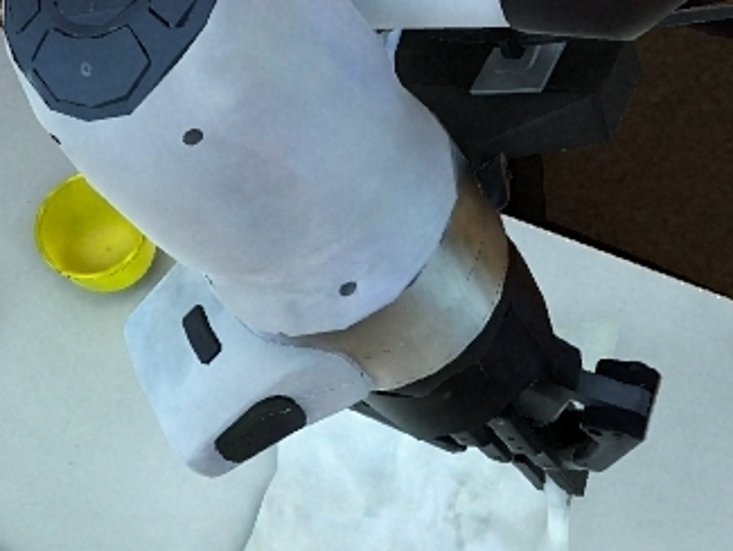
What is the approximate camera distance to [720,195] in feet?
6.046

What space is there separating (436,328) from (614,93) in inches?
4.20

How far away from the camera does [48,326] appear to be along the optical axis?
91.5cm

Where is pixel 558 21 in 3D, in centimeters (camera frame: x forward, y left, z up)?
(49.1, -5.3, 7.0)

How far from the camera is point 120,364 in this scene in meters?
0.902

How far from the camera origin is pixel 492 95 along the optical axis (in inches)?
23.53

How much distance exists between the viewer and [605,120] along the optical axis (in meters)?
0.585

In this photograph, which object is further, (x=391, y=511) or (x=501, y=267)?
(x=391, y=511)

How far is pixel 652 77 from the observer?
6.250 feet

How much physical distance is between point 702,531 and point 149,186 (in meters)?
0.454

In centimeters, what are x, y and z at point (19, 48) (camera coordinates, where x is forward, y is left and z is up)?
(45.8, 8.9, 5.8)

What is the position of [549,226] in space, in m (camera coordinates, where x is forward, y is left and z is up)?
(1.729, -0.178, 0.047)

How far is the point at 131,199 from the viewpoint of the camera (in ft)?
1.550

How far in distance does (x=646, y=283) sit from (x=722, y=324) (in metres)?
0.043

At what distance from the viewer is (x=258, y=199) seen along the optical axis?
0.469 meters

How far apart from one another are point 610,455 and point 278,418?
149 millimetres

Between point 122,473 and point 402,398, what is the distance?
12.71 inches

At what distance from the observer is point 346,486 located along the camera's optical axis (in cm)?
86.0

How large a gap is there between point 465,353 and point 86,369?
372mm
